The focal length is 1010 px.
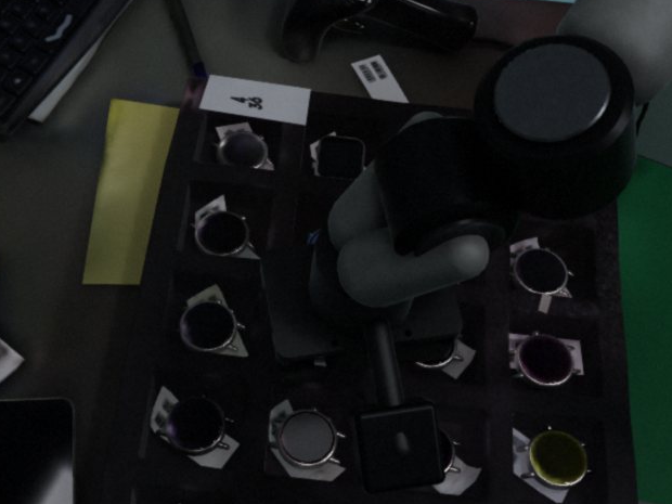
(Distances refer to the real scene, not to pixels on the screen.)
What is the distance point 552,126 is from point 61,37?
52.1cm

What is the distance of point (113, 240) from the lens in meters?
0.75

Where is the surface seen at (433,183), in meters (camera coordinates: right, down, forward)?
(0.042, -0.030, 0.443)

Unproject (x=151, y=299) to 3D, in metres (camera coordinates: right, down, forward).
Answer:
(-0.126, 0.033, 0.679)

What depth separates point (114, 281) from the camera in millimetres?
729

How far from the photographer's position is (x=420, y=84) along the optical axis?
85.2 cm

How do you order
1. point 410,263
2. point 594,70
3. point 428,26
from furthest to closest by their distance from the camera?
point 428,26
point 410,263
point 594,70

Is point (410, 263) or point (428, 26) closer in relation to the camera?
point (410, 263)

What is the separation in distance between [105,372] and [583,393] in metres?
0.33

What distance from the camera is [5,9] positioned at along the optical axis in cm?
81.4

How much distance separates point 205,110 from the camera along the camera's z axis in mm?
772

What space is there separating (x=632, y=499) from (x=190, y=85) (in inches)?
17.01

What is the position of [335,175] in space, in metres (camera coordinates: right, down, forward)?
(-0.001, -0.059, 0.765)

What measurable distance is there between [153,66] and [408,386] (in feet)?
1.18

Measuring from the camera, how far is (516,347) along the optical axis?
716 millimetres

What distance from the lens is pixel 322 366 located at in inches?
26.25

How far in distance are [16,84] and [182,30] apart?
15.2 cm

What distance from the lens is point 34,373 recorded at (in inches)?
27.11

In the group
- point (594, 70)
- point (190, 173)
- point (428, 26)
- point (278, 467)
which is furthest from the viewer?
point (428, 26)

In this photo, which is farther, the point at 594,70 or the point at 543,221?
the point at 543,221

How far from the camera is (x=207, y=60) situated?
0.85 metres

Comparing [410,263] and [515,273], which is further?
[515,273]

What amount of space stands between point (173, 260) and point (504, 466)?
0.26 metres
